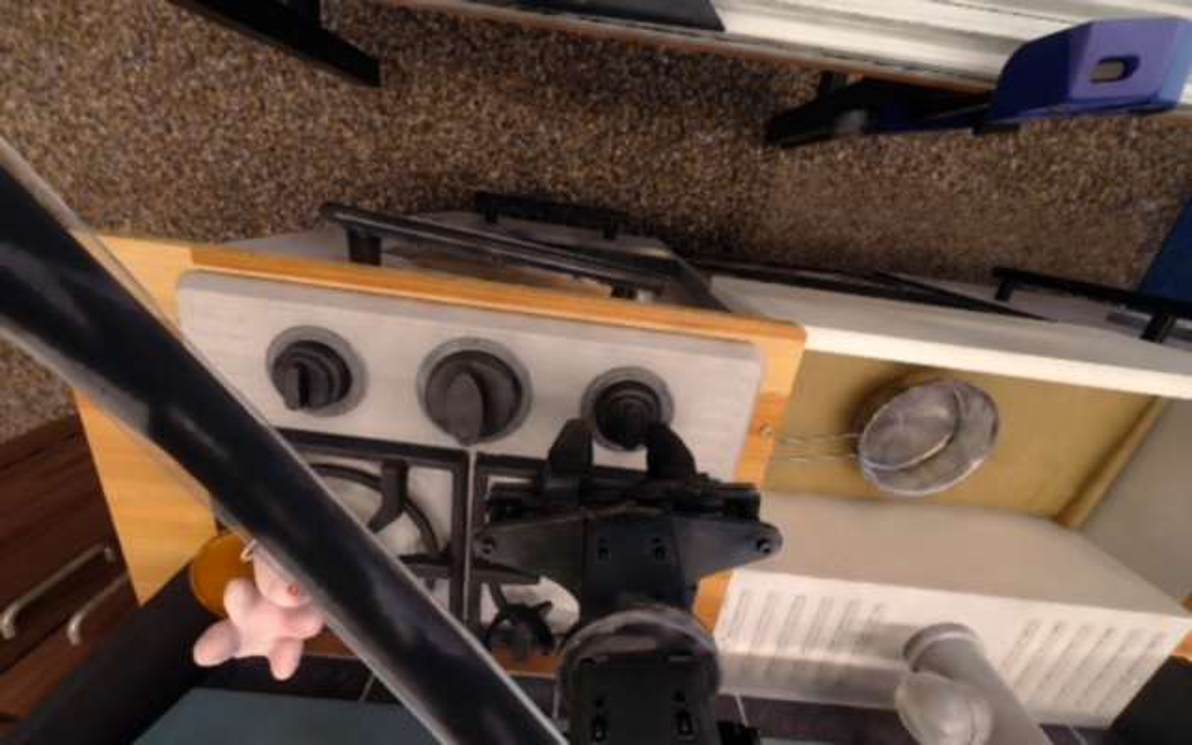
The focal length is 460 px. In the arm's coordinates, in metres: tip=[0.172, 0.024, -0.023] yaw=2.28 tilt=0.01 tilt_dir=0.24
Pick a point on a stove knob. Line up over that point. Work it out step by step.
Stove knob: at (617, 405)
Going straight down, the gripper lands at: (616, 422)
Offset right in the image: about -0.001 m
Offset up in the image: about 0.010 m
Image right, in the arm's axes = (cos(yaw), sin(yaw)) = (cos(2.28), sin(2.28)) = (-0.651, 0.759)
Image up, in the arm's axes = (-sin(yaw), cos(yaw)) = (-0.759, -0.651)
Move = offset right * image right + offset up * image up = -0.001 * (-0.651, 0.759) + 0.010 * (-0.759, -0.651) = (-0.007, -0.007) m
New position = tip + move = (0.172, 0.024) + (-0.007, -0.007) = (0.165, 0.017) m
Distance to move = sqrt((-0.007)^2 + (-0.007)^2) = 0.010 m
Lined up before moving (within 0.02 m)? 0.010 < 0.02, so yes
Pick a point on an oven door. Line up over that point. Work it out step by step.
Oven door: at (589, 239)
Going straight down, the gripper lands at: (616, 422)
Offset right in the image: about -0.019 m
Offset up in the image: about 0.051 m
Image right, in the arm's axes = (cos(yaw), sin(yaw)) = (cos(2.28), sin(2.28)) = (-0.651, 0.759)
Image up, in the arm's axes = (-sin(yaw), cos(yaw)) = (-0.759, -0.651)
Move = offset right * image right + offset up * image up = -0.019 * (-0.651, 0.759) + 0.051 * (-0.759, -0.651) = (-0.026, -0.048) m
New position = tip + move = (0.172, 0.024) + (-0.026, -0.048) = (0.146, -0.024) m
Distance to move = sqrt((-0.026)^2 + (-0.048)^2) = 0.055 m
Lined up before moving (within 0.02 m)? 0.055 >= 0.02, so no
